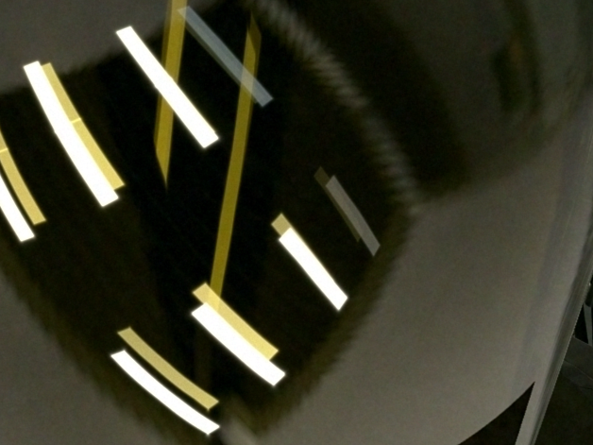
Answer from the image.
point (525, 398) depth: 3.3 inches
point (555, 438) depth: 4.6 inches
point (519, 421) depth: 3.4 inches
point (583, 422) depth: 4.2 inches
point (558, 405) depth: 4.5 inches
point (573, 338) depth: 5.1 inches
